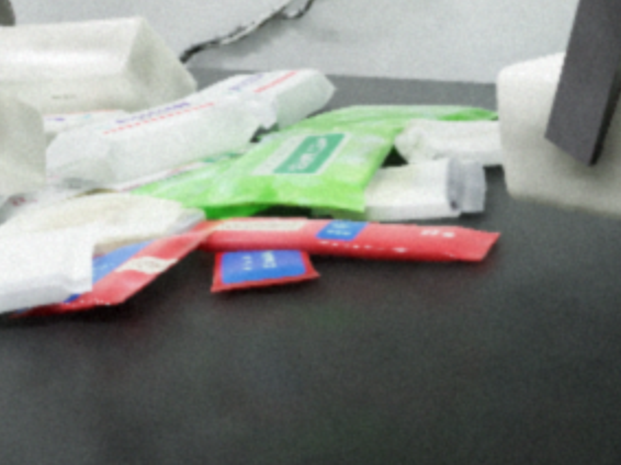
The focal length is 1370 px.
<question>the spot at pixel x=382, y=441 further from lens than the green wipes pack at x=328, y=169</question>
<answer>no</answer>
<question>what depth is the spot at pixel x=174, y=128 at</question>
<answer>804 mm from the camera.</answer>
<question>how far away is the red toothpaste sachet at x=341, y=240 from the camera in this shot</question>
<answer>It's 628 mm away.</answer>
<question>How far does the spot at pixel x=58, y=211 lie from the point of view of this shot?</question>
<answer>That's 727 mm.</answer>
